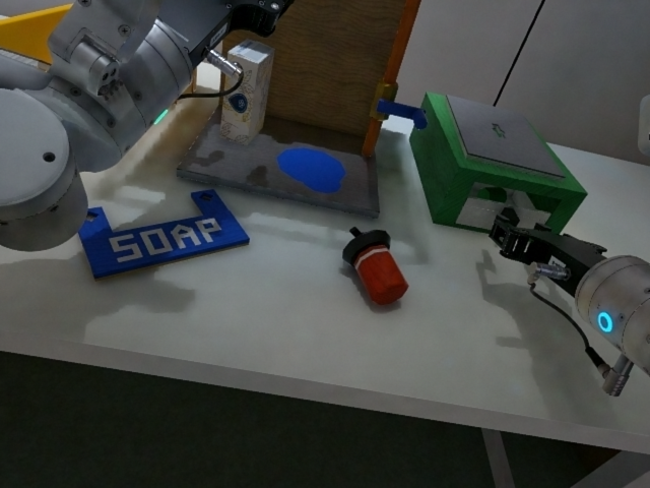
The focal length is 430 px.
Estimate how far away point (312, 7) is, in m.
0.50
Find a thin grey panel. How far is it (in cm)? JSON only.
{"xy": [484, 144], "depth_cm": 48.3}
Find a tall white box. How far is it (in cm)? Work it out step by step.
Position in the image: (238, 124)
Edges: (237, 143), (253, 40)
Span in the image = √((253 − 237)² + (143 − 40)²) = 104 px
Real span ≈ 11.4 cm
Depth = focal length × real span ÷ span in the image = 430 × 11.4 ÷ 104 = 47.1 cm
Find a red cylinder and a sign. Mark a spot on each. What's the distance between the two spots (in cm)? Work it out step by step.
Red cylinder: at (385, 273), depth ≈ 35.5 cm
Sign: at (175, 236), depth ≈ 37.1 cm
Gap in the image plane ≈ 18.1 cm
Depth gap = 37.1 − 35.5 = 1.6 cm
Distance = √(gap in the image plane² + depth gap²) = √(18.1² + 1.6²) = 18.2 cm
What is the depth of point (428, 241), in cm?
46.1
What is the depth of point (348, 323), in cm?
34.9
